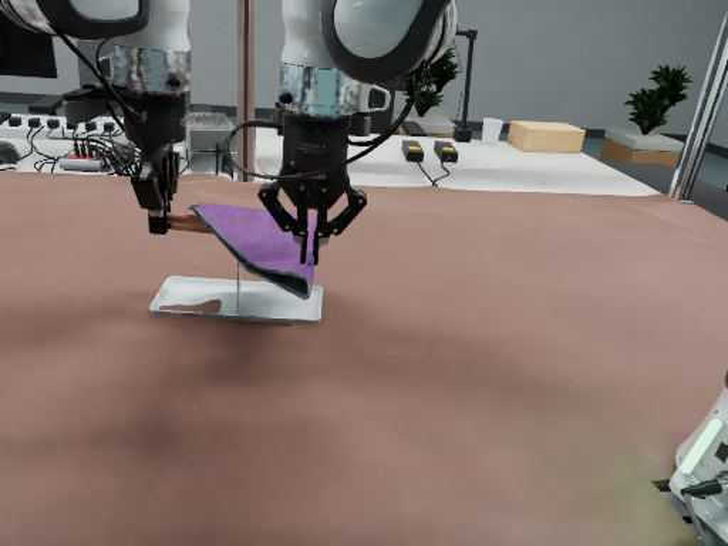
- What's the length of the vector from the light tan box at (523,138) to the white cup at (495,127)? A rough figure will do.
- 0.1 m
- Is the spot at (620,541) further away from the camera than the white cup at (495,127)?
- no
- So how far is the spot at (80,515) from the spot at (174,204)? A rough figure will do.
- 0.8 m
